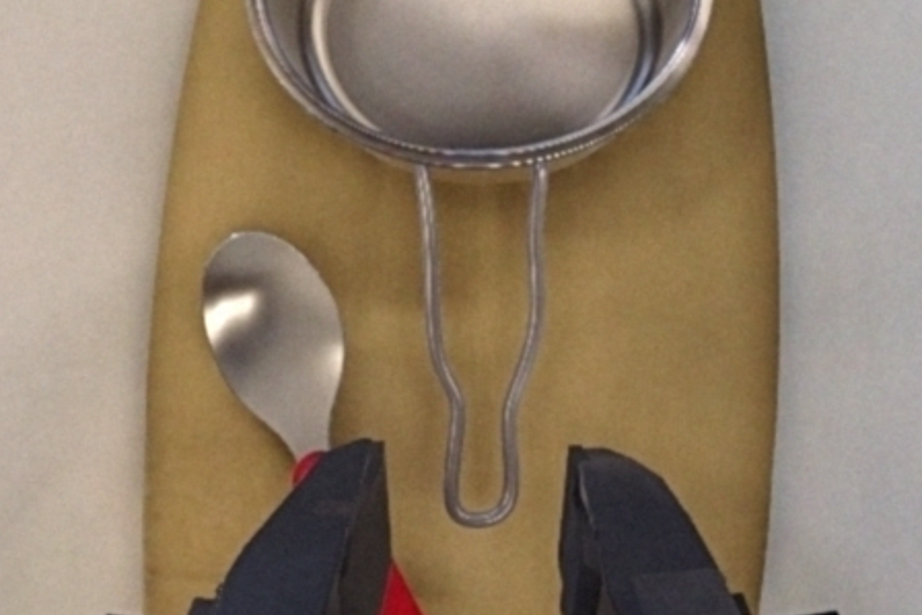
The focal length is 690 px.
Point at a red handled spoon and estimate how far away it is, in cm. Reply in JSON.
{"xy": [268, 299], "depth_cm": 14.8}
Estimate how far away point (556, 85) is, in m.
0.15
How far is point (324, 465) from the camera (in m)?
0.10
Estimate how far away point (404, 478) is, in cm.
14.7
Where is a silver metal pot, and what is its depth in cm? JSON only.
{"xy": [375, 7], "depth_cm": 15.5}
